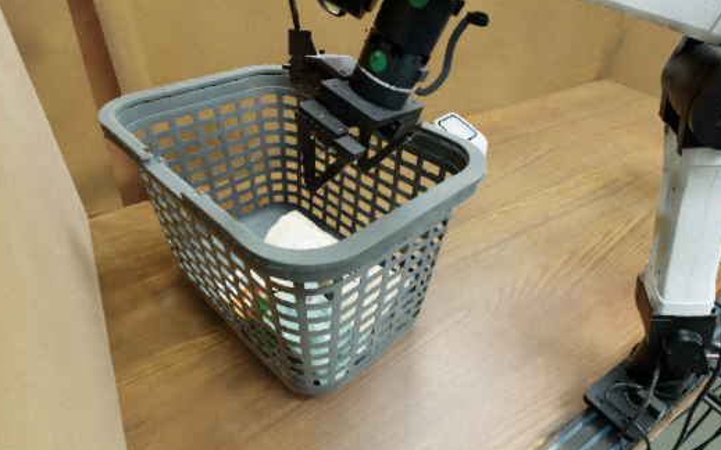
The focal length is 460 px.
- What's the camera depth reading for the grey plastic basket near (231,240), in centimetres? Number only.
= 39.9
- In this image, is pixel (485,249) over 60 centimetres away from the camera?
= Yes.
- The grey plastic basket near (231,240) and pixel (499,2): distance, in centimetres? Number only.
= 101.8
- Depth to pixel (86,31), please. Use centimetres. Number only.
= 79.3
